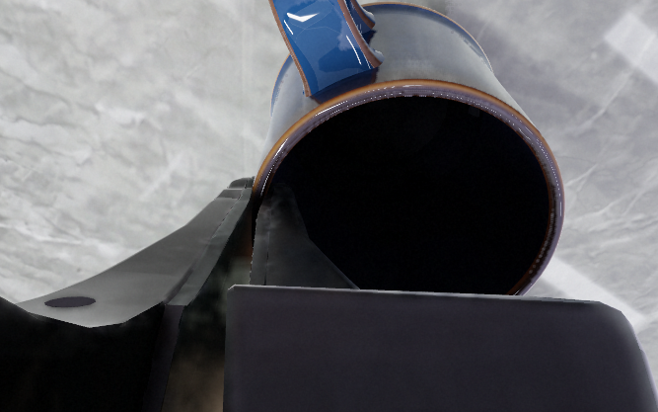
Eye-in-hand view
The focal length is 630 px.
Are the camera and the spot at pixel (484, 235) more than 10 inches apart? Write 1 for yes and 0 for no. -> 0
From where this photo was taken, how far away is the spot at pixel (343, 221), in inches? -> About 7.2 inches.
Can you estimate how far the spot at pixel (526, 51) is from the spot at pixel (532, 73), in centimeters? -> About 0.9 centimeters.
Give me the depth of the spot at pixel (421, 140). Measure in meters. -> About 0.200 meters.
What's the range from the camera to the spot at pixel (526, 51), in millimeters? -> About 221 millimeters.
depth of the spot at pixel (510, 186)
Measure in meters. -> About 0.157 meters.
